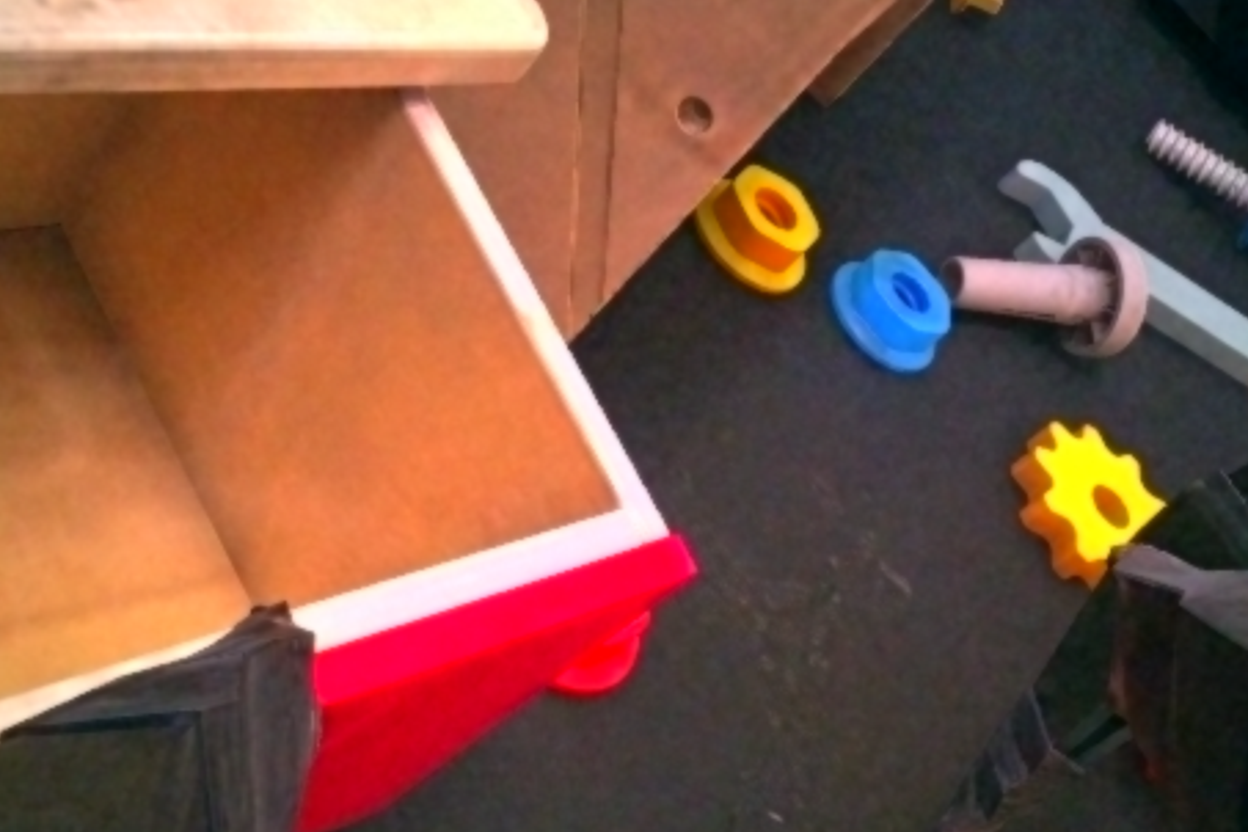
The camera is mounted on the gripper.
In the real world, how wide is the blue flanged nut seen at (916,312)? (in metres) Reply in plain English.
Close to 0.032 m.
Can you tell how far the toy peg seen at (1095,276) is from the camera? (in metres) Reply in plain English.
Somewhere near 0.510 m.
